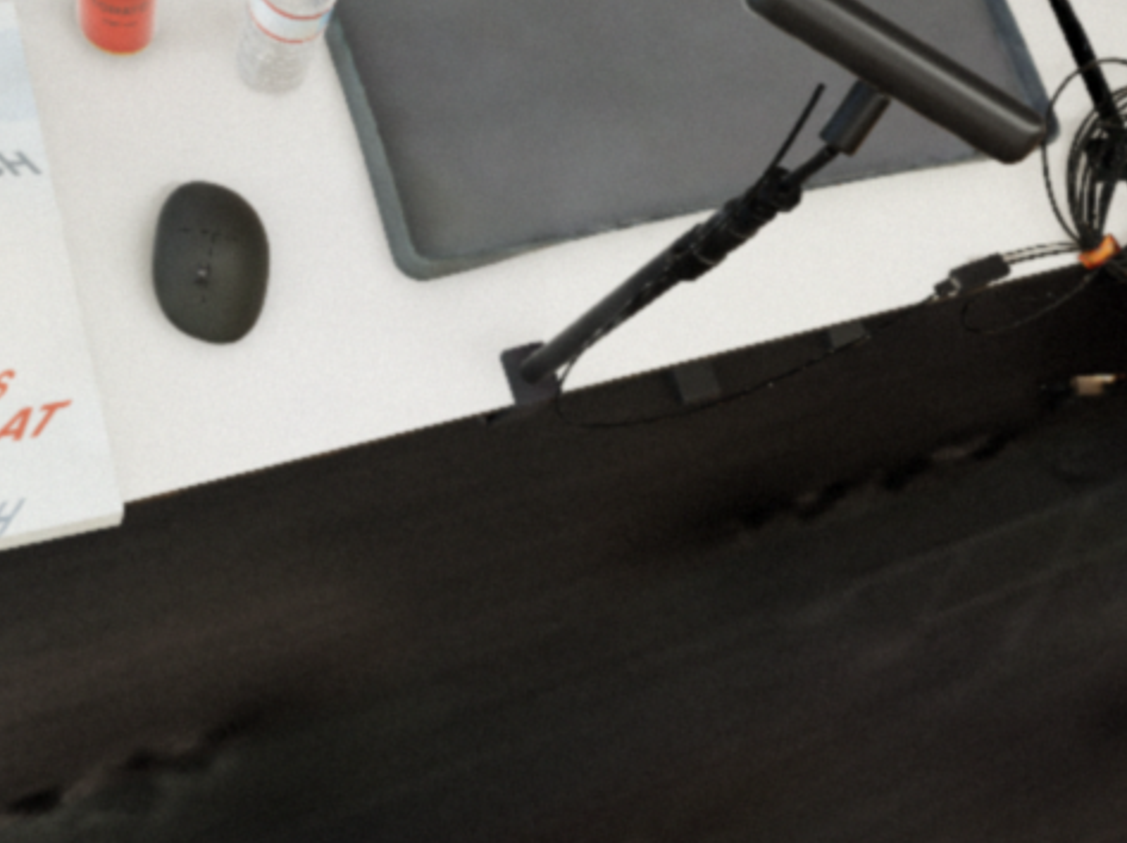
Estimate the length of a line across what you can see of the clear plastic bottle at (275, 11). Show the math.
True size ≈ 6.9 cm
Opposite edges: (245, 4), (325, 23)
Size in the image = √((325 − 245)² + (23 − 4)²) = 82 px
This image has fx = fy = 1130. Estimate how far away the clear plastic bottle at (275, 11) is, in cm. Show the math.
Depth = focal length × true size / size in the image = 1130 × 6.9 / 82 = 95.1 cm
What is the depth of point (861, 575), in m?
1.948
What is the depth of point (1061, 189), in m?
1.278
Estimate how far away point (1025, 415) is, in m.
2.146
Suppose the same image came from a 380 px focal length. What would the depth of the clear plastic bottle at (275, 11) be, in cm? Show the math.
Depth = focal length × true size / size in the image = 380 × 6.9 / 82 = 32.0 cm
